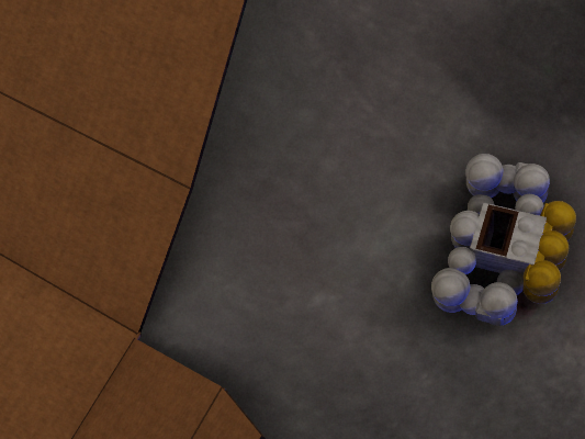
more distant of the spot at pixel (465, 104) / the yellow white block at (535, 258) ... the spot at pixel (465, 104)
real distance the spot at pixel (188, 167) to the yellow white block at (535, 258) ... 14.1 cm
distance from camera to the spot at pixel (165, 347) ... 39.1 cm
depth of the spot at pixel (147, 14) ... 37.7 cm
lens-to-spot at pixel (33, 11) distance ... 39.9 cm
camera depth of the spot at pixel (188, 167) ... 37.5 cm
the spot at pixel (555, 225) depth from viewpoint ... 35.3 cm
viewer distance to the spot at pixel (434, 438) ... 35.7 cm
